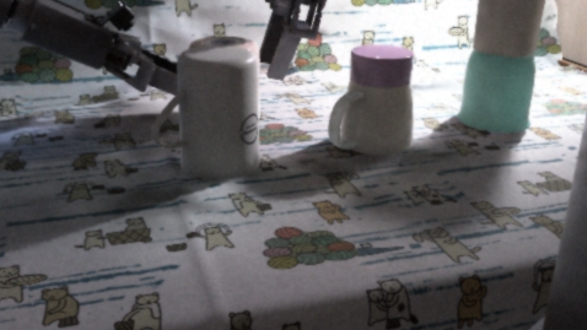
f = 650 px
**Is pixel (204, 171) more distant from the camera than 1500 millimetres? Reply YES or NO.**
NO

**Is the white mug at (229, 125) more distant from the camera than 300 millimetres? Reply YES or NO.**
YES

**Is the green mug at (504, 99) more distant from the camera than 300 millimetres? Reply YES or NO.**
YES

